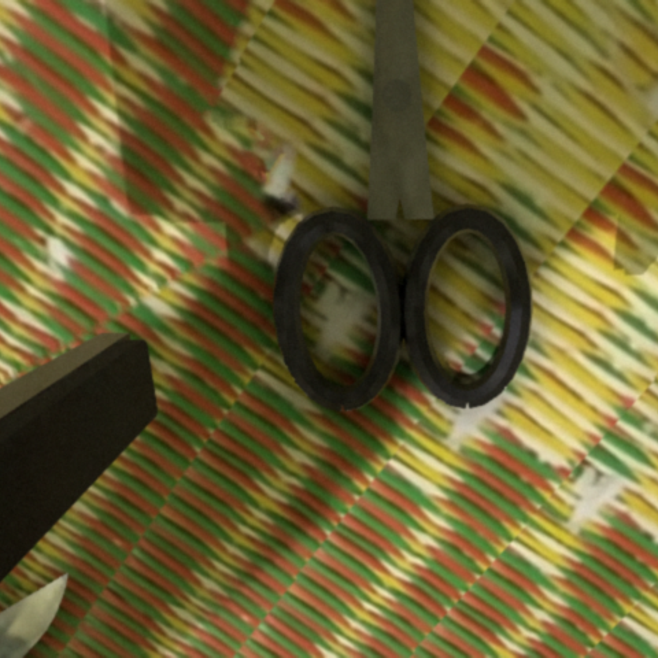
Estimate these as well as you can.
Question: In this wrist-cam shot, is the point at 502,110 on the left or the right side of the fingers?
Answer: Right

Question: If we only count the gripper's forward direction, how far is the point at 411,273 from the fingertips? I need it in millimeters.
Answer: 38 mm

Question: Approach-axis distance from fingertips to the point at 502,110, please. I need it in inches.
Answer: 1.8 in

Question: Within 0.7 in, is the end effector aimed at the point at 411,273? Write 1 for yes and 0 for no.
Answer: 1

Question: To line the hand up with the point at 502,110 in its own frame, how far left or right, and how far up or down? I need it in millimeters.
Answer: Right: 20 mm, up: 40 mm

